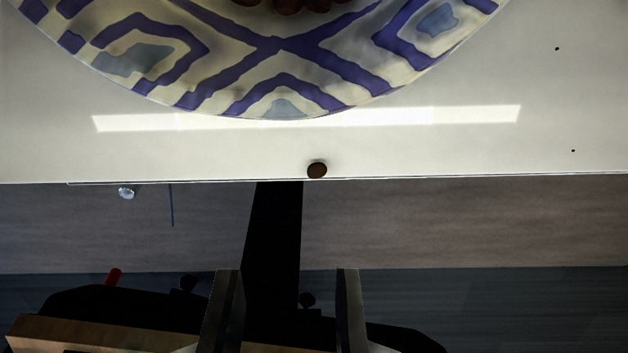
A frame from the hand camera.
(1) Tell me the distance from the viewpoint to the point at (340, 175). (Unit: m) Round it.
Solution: 0.18 m
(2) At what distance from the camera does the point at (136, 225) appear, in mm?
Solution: 1419 mm
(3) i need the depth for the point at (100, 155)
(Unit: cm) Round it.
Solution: 17 cm
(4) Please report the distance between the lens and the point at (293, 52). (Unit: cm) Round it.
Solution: 12 cm
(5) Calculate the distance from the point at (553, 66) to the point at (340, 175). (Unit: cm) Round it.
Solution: 9 cm
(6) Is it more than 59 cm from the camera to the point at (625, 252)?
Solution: yep
